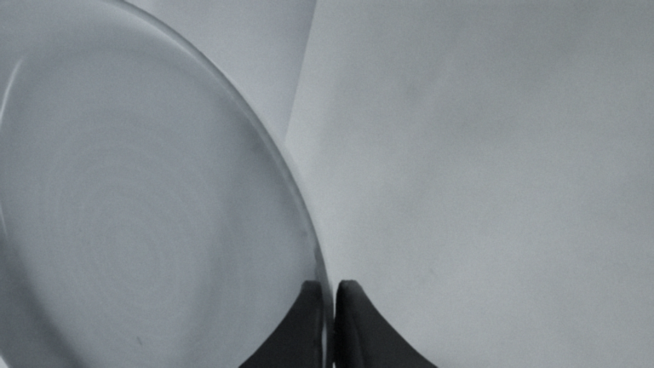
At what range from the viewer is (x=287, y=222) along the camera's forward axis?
119 mm

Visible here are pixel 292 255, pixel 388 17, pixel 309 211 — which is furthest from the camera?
pixel 388 17

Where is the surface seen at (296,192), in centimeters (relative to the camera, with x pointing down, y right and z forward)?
(0.2, -0.7, 9.3)

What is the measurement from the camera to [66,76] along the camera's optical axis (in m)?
0.141

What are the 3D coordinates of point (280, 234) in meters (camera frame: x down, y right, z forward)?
(0.016, -0.015, 0.121)

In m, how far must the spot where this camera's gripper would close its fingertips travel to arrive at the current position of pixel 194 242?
0.056

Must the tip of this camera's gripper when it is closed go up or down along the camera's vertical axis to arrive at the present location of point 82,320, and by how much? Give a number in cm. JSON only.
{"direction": "down", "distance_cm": 2.4}

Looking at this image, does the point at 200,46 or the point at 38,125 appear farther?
the point at 200,46

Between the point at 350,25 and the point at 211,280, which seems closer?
the point at 211,280

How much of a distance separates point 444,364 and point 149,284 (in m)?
0.166

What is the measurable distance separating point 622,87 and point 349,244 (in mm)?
203

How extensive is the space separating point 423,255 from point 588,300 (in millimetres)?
90

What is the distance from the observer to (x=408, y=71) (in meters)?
0.222

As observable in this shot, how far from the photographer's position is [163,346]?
0.517ft

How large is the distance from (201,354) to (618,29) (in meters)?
0.191

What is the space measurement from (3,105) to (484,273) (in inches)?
8.89

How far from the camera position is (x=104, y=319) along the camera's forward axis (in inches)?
6.66

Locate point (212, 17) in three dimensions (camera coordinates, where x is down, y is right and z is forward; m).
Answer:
(-0.122, -0.084, 0.280)

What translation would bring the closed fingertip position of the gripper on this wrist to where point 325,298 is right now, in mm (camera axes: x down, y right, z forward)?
(-10, -1, -16)

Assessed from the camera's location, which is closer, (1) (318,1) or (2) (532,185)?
(2) (532,185)

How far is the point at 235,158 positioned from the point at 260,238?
27 millimetres

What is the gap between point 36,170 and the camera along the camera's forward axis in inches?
6.40

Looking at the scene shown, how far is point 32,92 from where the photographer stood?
0.151 metres

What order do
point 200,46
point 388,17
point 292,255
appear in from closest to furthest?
1. point 292,255
2. point 388,17
3. point 200,46

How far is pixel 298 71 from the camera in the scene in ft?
1.124

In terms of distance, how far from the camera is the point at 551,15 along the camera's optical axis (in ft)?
0.488

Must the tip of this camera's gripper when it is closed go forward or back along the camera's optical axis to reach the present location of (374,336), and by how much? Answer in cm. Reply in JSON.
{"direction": "back", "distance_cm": 3.6}
